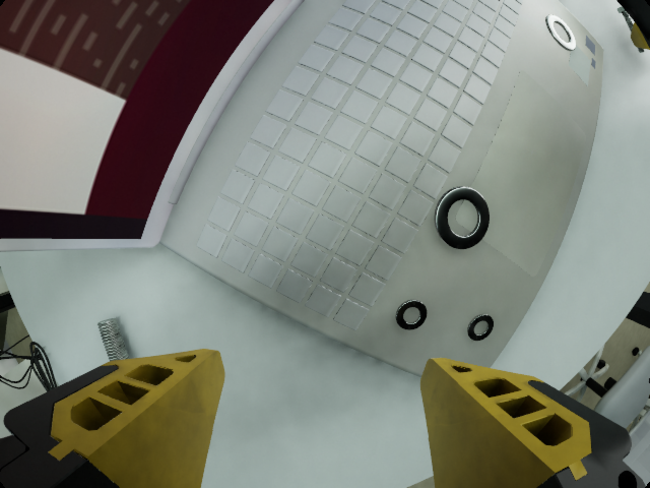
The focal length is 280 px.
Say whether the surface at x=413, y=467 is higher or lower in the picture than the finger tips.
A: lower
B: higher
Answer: A
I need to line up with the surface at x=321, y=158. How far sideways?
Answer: 0.3 cm to the left.
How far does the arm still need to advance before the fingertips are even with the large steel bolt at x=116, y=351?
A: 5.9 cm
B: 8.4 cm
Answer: A
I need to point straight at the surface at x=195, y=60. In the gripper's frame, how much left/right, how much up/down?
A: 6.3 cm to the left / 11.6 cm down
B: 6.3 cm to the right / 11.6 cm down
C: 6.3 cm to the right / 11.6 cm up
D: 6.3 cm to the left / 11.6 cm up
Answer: D
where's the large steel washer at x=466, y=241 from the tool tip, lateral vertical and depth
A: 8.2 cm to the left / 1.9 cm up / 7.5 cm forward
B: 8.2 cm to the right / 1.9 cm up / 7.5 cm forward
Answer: B
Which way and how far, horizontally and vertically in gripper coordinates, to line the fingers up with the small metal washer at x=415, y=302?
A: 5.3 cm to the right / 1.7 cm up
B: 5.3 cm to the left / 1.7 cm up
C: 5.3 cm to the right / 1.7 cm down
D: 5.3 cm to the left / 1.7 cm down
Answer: C
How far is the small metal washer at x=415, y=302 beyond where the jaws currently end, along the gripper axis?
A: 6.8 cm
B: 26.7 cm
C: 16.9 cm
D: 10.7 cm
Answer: A
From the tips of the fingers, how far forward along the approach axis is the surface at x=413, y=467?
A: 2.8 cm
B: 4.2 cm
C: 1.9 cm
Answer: B
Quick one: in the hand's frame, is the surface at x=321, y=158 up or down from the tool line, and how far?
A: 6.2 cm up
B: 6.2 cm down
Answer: A
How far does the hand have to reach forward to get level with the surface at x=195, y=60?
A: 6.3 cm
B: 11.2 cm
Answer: A
